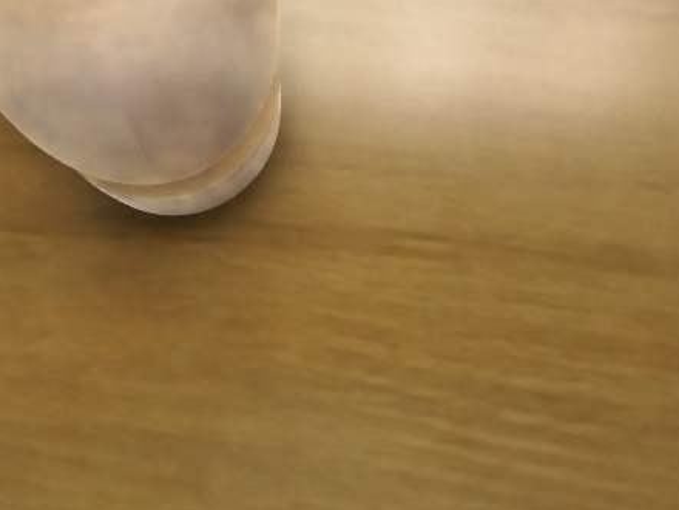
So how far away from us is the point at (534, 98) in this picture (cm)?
The point at (534, 98) sits about 11.6 cm away.
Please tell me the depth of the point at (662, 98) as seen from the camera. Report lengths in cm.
11.8 cm.
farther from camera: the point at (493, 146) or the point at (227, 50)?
The point at (493, 146) sits farther back.
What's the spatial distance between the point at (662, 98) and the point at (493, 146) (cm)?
I get 3.3 cm.
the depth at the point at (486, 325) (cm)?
Its depth is about 11.1 cm.
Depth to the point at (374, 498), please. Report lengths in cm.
Looks like 10.6 cm.
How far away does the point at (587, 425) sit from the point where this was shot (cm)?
The point at (587, 425) sits about 11.1 cm away.
